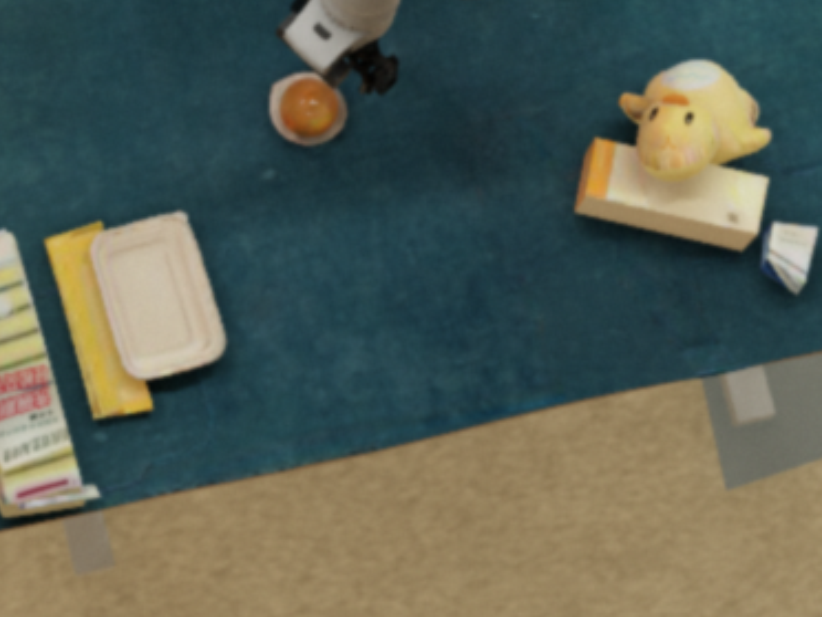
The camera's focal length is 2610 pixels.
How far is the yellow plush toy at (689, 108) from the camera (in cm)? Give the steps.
Physical size ~ 12.5 cm
Edge pixels: (673, 66), (711, 163)
Size in pixels = sqrt((711 - 673)**2 + (163 - 66)**2) = 104 px
Depth = focal length * physical size / size in pixels = 2610 * 12.5 / 104 = 313.7 cm
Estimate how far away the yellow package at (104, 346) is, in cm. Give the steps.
Physical size ~ 23.2 cm
Edge pixels: (72, 230), (123, 413)
Size in pixels = sqrt((123 - 72)**2 + (413 - 230)**2) = 190 px
Depth = focal length * physical size / size in pixels = 2610 * 23.2 / 190 = 318.7 cm
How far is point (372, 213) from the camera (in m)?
3.148
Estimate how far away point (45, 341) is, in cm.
311.2
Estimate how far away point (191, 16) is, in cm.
317.8
